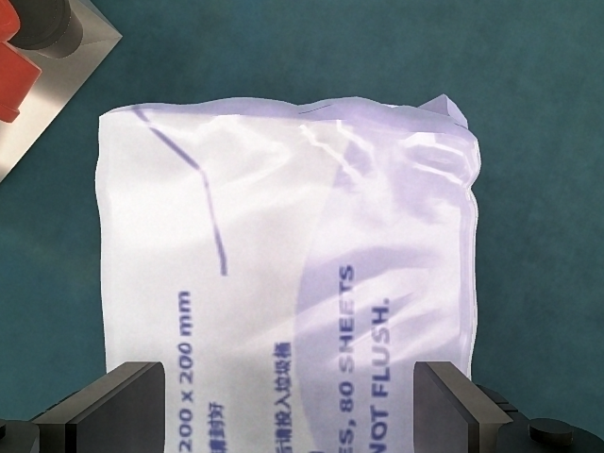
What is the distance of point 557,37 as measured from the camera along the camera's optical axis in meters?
0.23

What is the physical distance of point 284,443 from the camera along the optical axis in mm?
134

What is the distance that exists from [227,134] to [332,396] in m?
0.07

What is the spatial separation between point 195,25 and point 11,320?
16.0cm

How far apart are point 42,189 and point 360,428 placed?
185 mm

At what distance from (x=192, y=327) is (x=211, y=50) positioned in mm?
150

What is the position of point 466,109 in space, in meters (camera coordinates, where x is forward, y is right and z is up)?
(0.234, 0.077, 0.054)

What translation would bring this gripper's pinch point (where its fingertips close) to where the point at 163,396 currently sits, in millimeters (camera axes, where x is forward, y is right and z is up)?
(4, -26, 3)

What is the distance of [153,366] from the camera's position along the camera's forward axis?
0.327 feet

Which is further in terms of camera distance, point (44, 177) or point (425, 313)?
point (44, 177)

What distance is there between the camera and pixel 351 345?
0.13 metres

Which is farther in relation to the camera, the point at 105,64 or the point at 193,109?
the point at 105,64

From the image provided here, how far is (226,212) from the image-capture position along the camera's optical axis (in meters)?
0.13

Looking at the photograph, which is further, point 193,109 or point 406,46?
point 406,46

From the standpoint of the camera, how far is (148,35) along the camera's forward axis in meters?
0.24

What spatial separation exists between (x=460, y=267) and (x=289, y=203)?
0.05 metres

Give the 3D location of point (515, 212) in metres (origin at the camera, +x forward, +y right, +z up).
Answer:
(0.233, 0.100, 0.006)

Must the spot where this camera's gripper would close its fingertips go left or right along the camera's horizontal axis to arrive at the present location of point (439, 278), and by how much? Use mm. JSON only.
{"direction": "right", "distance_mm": 39}

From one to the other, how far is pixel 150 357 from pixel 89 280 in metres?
0.12

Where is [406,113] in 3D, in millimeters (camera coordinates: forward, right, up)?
(136, 28, 31)

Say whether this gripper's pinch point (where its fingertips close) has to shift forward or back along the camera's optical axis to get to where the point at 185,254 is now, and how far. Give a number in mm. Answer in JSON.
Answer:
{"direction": "forward", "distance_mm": 30}

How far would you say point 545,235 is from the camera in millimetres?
233

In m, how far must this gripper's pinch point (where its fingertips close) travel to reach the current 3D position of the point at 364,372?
0.04

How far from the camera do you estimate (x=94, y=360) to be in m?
0.24

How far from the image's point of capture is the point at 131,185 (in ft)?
0.44
